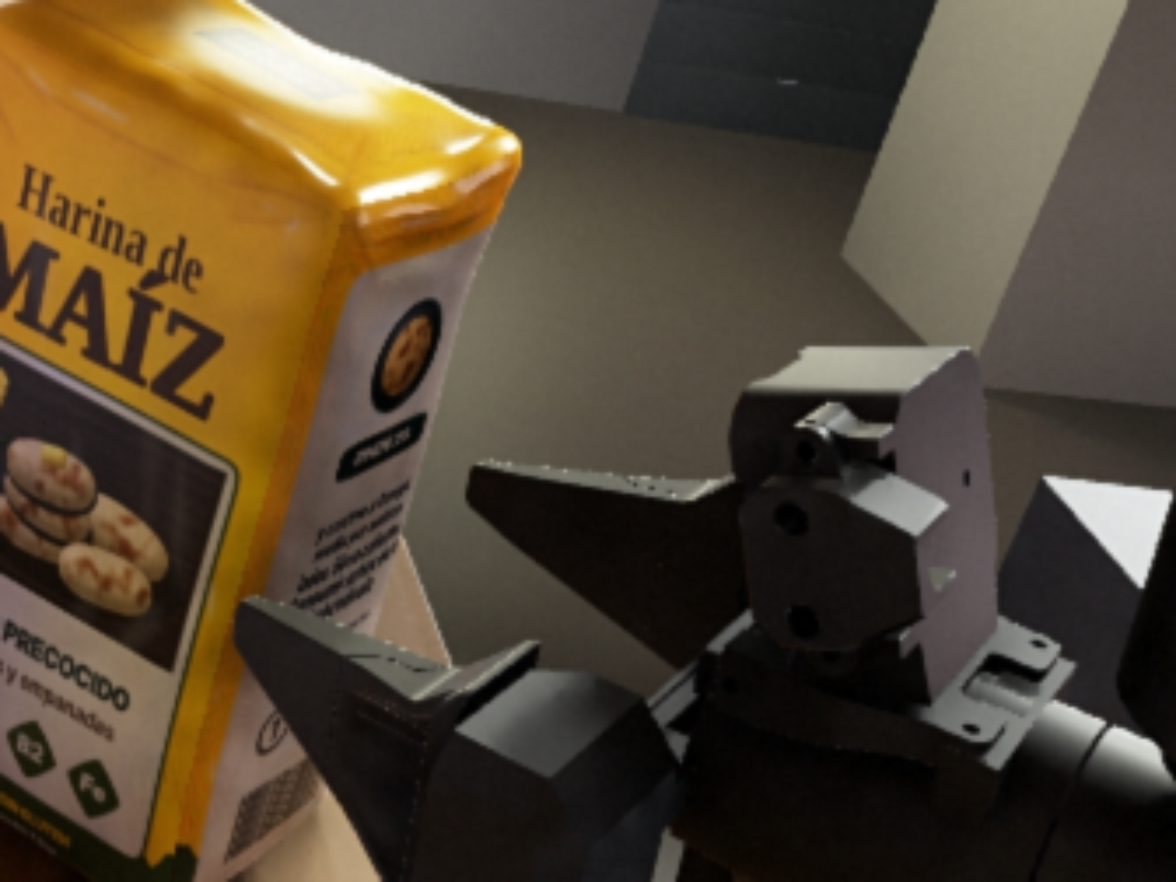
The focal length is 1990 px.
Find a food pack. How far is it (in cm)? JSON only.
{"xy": [316, 211], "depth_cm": 38.7}
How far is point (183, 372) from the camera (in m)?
0.414
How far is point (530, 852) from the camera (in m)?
0.317
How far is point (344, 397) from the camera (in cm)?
41.7
